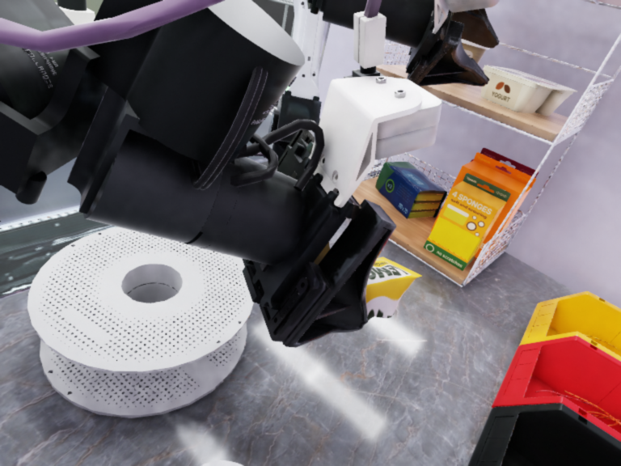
1. What's the depth to the spot at pixel x=433, y=205? [centimetres] Return JSON.
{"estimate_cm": 72.8}
2. How far does the spot at pixel x=593, y=429 lie from the point of view of this shot? [centimetres] Return JSON.
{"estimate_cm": 33.9}
3. Depth to the cream container near x=503, y=81, please. [centimetres] Return JSON.
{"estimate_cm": 54.3}
4. Report the depth value at the white wire shelf rack near x=538, y=125. [centimetres] Return JSON.
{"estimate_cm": 50.0}
5. please estimate depth for the yellow bin near x=559, y=311
[centimetres] Return JSON.
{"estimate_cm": 55.1}
6. Work out how far the spot at pixel x=34, y=146 is from the camera's viewpoint. [centimetres] Return JSON.
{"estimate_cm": 15.1}
7. depth from camera for the spot at pixel x=41, y=290
[centimetres] Return JSON.
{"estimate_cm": 34.3}
